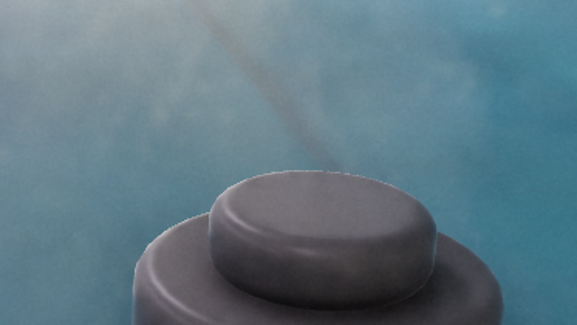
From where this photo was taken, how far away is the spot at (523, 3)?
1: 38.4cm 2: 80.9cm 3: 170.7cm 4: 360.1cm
1

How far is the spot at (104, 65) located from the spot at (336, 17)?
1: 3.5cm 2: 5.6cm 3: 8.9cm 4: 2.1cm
3

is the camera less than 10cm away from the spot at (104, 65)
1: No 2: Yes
1

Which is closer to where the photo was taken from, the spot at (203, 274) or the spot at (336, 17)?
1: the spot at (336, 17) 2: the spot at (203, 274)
2

